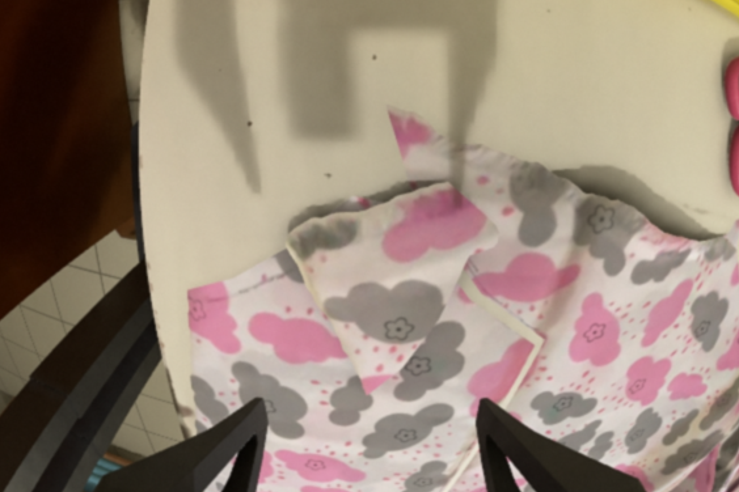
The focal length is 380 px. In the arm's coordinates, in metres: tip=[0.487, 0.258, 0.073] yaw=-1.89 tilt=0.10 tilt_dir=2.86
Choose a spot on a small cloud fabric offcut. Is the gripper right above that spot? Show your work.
Small cloud fabric offcut: at (419, 232)
Going straight down, the gripper lands at: (372, 324)
Error right in the picture ≈ 0.021 m
Error up in the picture ≈ 0.050 m
Picture right, in the arm's axes = (cos(yaw), sin(yaw)) = (cos(-1.89), sin(-1.89)) = (-0.314, -0.949)
Picture up, in the arm's axes = (-sin(yaw), cos(yaw)) = (0.949, -0.314)
Move = error right × picture right + error up × picture up = 0.021 × (-0.314, -0.949) + 0.050 × (0.949, -0.314) = (0.041, -0.036) m
Goal = tip + move = (0.487, 0.258) + (0.041, -0.036) = (0.528, 0.222) m
Length of the move = √(0.041² + (-0.036)²) = 0.055 m
Lined up (within 0.02 m)? 0.055 ≥ 0.02, so no
